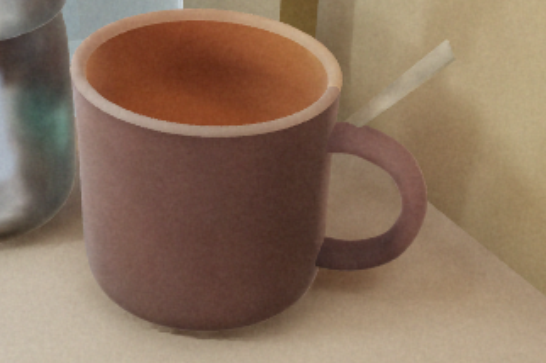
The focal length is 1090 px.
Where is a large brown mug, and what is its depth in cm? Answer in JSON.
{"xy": [183, 206], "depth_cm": 36.3}
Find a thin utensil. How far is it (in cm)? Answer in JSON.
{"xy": [414, 78], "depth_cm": 37.7}
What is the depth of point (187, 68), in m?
0.427
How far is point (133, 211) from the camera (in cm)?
36.9
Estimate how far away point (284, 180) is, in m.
0.370
